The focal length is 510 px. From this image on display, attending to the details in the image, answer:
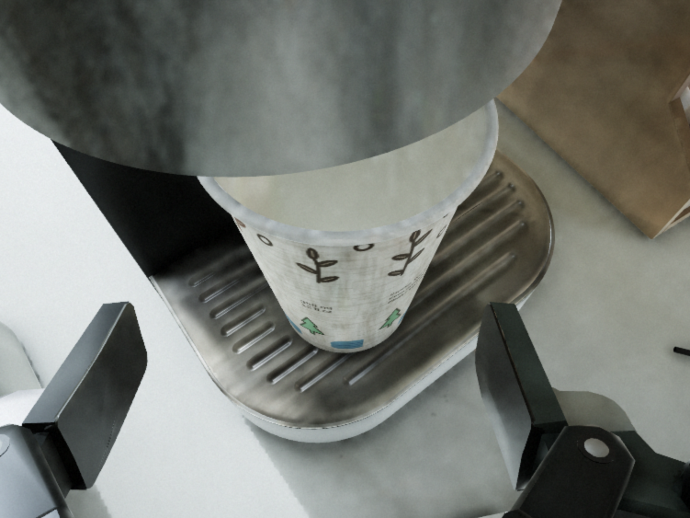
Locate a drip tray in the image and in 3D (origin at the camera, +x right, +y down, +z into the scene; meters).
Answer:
(394, 406), at (0.023, 0.067, 0.234)

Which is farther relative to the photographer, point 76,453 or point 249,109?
point 76,453

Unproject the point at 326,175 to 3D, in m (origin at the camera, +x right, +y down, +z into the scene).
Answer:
(-0.008, -0.036, 0.219)

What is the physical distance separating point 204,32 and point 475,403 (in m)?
0.240

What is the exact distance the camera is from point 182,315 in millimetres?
240

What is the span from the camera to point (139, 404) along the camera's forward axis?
0.260 metres

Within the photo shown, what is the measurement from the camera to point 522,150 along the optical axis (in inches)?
13.47

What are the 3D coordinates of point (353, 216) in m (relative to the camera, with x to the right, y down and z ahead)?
(0.004, -0.020, 0.241)

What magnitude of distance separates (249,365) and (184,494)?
72 mm

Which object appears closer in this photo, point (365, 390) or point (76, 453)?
point (76, 453)

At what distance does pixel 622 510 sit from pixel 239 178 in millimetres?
144

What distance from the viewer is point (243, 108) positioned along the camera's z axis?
0.064 m

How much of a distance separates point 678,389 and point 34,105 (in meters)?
0.299

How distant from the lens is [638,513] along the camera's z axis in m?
0.081

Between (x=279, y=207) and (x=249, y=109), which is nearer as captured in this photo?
(x=249, y=109)

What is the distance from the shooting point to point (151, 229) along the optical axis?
0.751 ft

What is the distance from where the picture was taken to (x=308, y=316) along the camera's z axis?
0.190 m

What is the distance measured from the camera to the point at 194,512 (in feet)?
0.770
